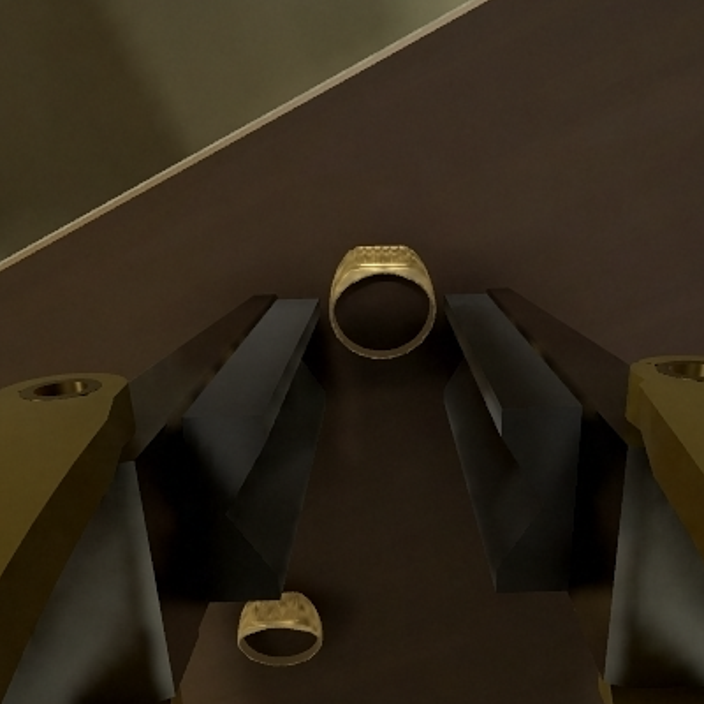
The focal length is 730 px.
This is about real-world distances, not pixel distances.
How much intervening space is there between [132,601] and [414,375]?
3.58 inches

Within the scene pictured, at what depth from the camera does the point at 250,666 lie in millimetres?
166

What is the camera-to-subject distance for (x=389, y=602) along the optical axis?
0.526ft

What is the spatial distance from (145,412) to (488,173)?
0.272 feet

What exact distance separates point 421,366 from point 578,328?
1.21 inches

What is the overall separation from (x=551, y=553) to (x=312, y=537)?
91 mm

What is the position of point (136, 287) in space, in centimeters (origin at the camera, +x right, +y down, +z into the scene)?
(-3.8, -1.1, 13.5)

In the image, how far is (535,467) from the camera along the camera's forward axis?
0.07 metres

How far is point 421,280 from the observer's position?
0.13 metres

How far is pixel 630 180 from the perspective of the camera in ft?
0.43

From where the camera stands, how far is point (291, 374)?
0.295 ft

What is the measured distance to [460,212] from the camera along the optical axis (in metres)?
0.13

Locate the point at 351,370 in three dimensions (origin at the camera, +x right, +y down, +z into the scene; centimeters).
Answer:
(0.0, 0.4, 14.1)

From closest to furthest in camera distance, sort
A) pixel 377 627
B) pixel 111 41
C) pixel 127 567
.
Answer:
pixel 127 567 < pixel 377 627 < pixel 111 41

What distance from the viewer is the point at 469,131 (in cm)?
12.7

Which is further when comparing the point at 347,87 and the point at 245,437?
the point at 347,87
